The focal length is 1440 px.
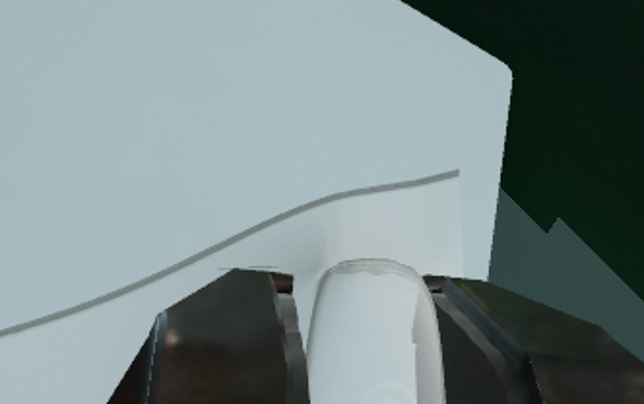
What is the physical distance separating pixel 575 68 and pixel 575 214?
0.156 ft

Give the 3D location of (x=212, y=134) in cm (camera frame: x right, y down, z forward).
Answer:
(-2.2, -1.3, 28.8)

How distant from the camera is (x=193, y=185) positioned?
0.28 metres

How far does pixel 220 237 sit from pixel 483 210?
0.07 m

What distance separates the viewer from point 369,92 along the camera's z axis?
0.32 metres

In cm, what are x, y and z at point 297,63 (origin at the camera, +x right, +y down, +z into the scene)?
(-0.5, -3.0, 31.0)

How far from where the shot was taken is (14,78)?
0.877ft

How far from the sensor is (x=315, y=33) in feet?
1.04

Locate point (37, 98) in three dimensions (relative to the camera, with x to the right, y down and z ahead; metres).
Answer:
(-0.053, -0.020, 0.268)

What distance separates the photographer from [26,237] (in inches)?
9.94

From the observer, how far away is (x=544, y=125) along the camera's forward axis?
1.245 feet

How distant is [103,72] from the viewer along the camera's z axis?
0.917ft

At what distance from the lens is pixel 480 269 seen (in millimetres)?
312

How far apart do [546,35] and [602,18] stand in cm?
2.6

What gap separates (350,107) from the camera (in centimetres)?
31.3
